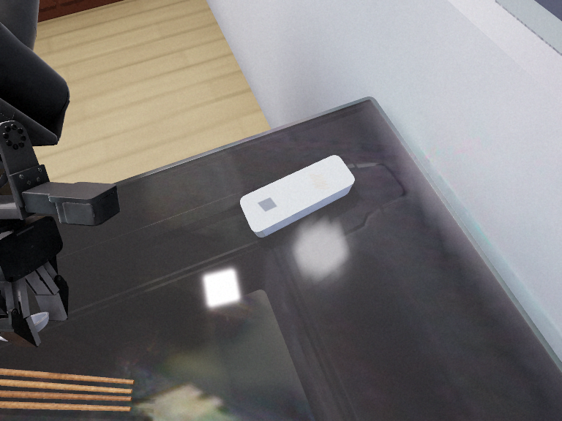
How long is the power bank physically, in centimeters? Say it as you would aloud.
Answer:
seventeen centimetres
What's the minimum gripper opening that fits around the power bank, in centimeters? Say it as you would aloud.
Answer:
six centimetres
